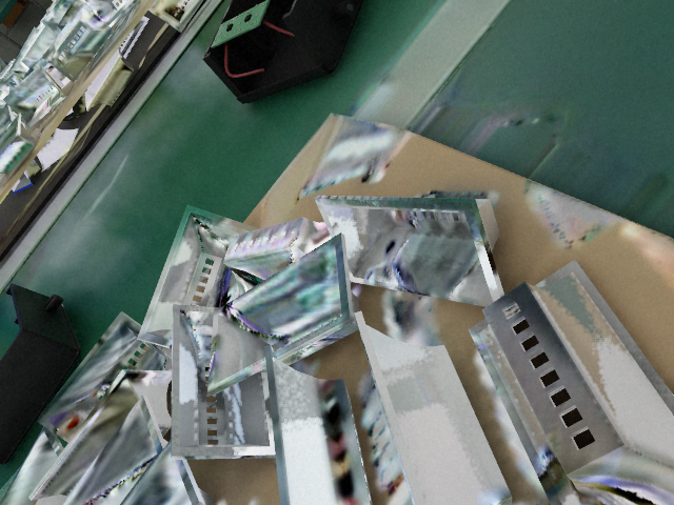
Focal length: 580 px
Operator: farther from camera: pixel (98, 109) or the slotted silver casing located at (609, 351)?
Robot: Pixel (98, 109).
Operator: farther from camera: pixel (436, 483) or pixel (190, 282)?
Robot: Pixel (190, 282).
Operator: farther from camera: pixel (612, 302) or pixel (74, 157)?
Robot: Pixel (74, 157).
Operator: Where along the depth axis is pixel (72, 431), counting from the camera, in mm?
Robot: 260 mm.
Operator: depth from camera for pixel (320, 46)
Use mm.
Robot: 296 mm.
